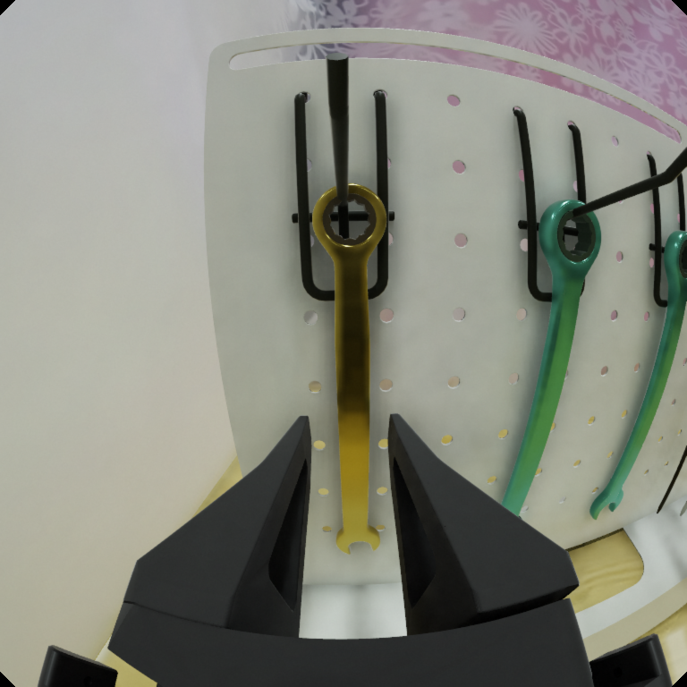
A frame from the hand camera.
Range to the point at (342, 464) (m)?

0.120

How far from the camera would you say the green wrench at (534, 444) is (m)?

0.116

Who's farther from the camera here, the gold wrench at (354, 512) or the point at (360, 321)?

gold wrench at (354, 512)

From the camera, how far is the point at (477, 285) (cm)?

10.7

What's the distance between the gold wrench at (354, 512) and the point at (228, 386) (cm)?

7.5

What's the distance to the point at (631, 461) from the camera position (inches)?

4.8

